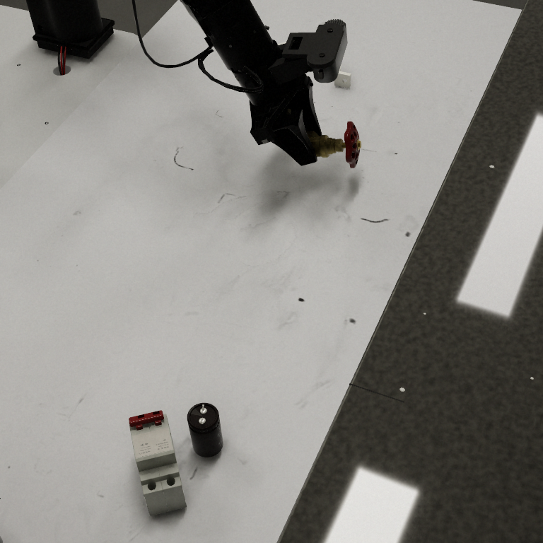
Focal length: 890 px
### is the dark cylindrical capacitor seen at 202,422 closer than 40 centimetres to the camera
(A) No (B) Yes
A

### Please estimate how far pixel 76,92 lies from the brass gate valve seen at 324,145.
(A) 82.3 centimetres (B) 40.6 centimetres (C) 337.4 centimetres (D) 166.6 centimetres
B

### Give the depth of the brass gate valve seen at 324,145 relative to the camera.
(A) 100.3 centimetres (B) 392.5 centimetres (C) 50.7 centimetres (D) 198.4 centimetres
A

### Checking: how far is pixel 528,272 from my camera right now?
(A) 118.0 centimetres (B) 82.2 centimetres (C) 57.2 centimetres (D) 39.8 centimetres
B

